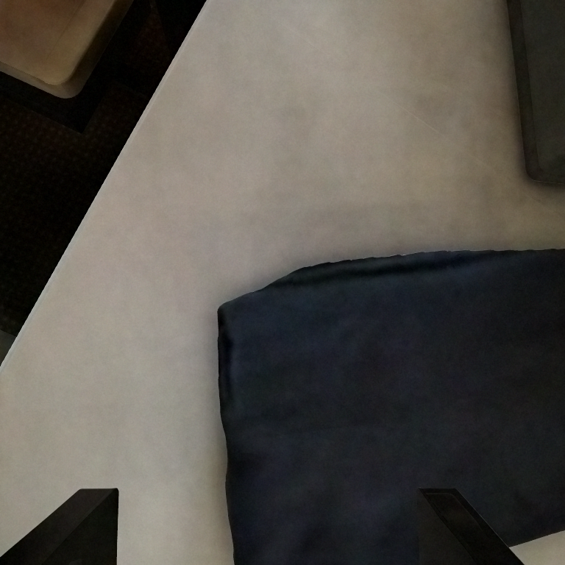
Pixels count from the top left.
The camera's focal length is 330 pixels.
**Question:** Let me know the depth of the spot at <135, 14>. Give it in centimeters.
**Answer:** Around 93.5 centimeters

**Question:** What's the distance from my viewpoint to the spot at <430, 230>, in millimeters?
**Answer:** Around 181 millimeters

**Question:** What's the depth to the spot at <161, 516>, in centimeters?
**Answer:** Around 15.3 centimeters

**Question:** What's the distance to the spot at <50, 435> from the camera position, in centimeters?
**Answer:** Around 15.0 centimeters

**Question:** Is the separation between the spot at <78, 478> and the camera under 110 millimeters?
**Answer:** No

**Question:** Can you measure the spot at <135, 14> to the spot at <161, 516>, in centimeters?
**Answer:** Around 122.0 centimeters

